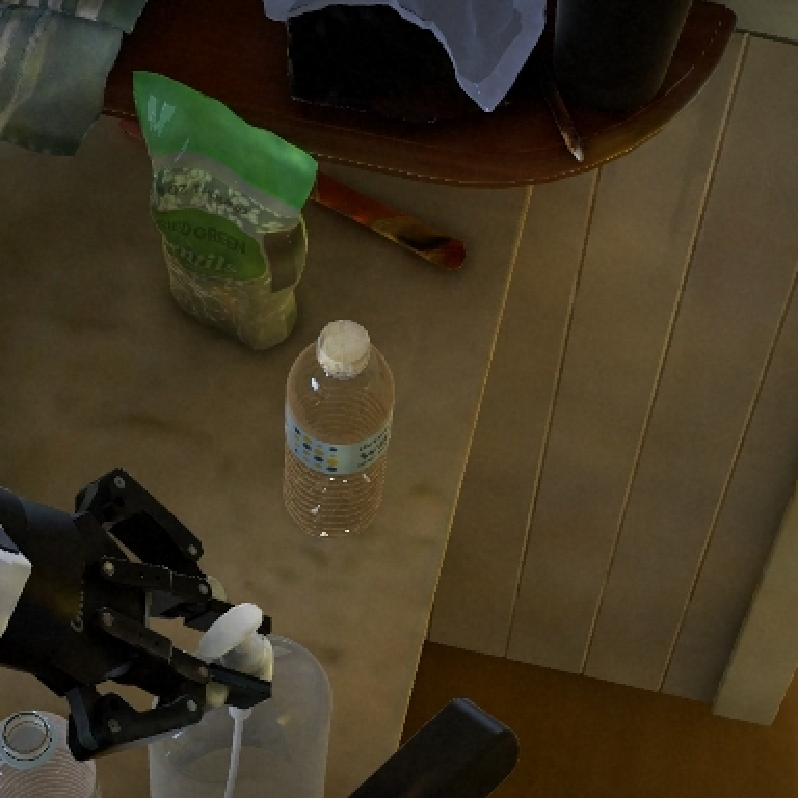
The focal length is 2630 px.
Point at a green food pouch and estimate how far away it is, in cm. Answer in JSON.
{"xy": [244, 204], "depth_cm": 153.4}
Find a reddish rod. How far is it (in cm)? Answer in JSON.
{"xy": [433, 246], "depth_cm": 170.3}
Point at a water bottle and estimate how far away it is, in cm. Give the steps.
Pixel: (352, 454)
Endpoints: (287, 438), (388, 442)
Apparent size = sqrt((388 - 287)^2 + (442 - 438)^2) = 101 px
Physical size ≈ 5.8 cm
Distance = focal length * physical size / apparent size = 2630 * 5.8 / 101 = 151.0 cm
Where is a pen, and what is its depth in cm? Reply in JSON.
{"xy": [566, 129], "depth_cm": 157.5}
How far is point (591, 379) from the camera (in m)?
2.059
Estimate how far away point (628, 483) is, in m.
2.193
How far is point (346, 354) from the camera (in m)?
1.445
